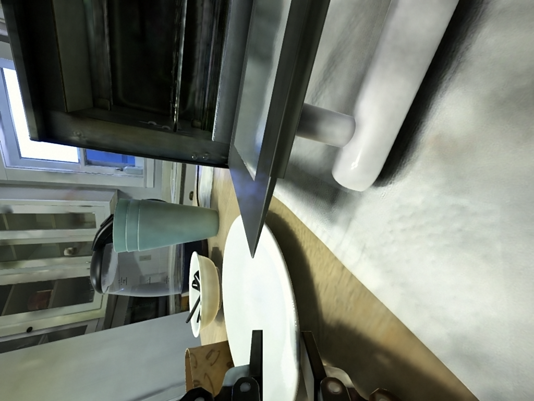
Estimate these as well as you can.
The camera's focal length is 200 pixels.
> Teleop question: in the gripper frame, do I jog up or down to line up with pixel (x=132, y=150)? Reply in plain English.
In the tool frame, pointing straight at pixel (x=132, y=150) requires the gripper to move up.
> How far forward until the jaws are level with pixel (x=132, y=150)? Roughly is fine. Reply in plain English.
Projected onto the approach axis, the distance from the fingertips to pixel (x=132, y=150) comes to 3 inches.
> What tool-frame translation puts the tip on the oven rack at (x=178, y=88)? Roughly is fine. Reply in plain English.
My fingers reach the oven rack at (x=178, y=88) once I move 4 inches left, 8 inches up and 3 inches forward.
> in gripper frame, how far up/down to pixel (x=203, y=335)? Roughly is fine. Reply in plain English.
For the arm to point straight at pixel (x=203, y=335), its up/down shift in the tool frame is 9 inches down.
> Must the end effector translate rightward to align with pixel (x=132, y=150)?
no
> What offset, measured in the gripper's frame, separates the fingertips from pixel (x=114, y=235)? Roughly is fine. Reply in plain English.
The end effector reaches pixel (x=114, y=235) with its fingertips after moving 9 inches left, 2 inches up and 6 inches forward.
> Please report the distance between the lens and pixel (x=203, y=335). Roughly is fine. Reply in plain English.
Relative to the camera, pixel (x=203, y=335) sits at a depth of 19 inches.
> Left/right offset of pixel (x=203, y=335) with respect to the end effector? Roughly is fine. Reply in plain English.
Seen from the wrist camera, pixel (x=203, y=335) is offset from the fingertips by 6 inches left.
